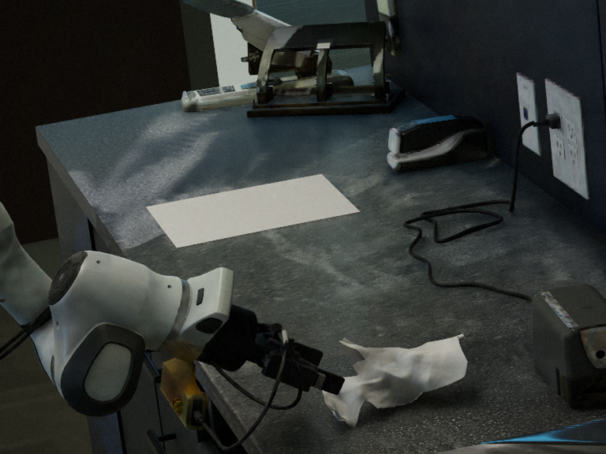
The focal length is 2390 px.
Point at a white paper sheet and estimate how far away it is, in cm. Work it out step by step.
Position in the image: (262, 202)
Endpoints: (160, 227), (339, 192)
Size in pixels = √((339 − 160)² + (227 − 192)²) = 182 px
Actual size ≈ 28.4 cm
Distance from the camera = focal length × actual size ÷ size in pixels = 2390 × 28.4 ÷ 182 = 372.9 cm
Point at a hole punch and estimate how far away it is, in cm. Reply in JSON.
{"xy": [304, 41], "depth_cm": 416.0}
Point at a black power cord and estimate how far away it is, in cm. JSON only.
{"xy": [510, 202], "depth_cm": 346.9}
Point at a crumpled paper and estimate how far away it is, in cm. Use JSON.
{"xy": [386, 370], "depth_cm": 283.3}
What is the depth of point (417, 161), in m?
3.741
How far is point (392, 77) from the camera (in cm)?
426.8
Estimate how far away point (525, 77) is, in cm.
355.0
